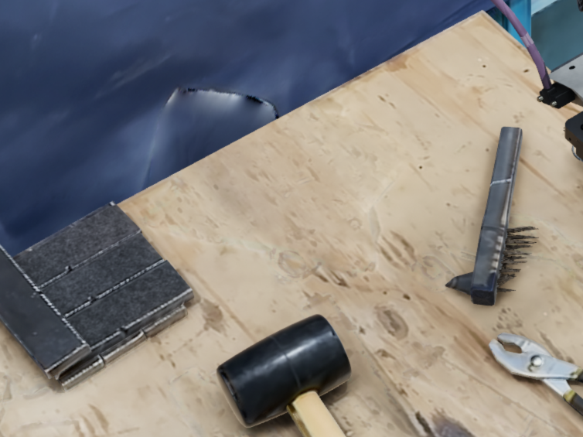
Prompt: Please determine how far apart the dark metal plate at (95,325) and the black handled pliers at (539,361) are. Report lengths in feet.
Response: 1.2ft.

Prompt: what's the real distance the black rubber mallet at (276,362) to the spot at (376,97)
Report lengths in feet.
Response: 1.2ft.

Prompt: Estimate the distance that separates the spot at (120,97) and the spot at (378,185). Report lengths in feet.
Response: 0.8ft.

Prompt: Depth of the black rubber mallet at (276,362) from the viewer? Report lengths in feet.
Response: 3.9ft.

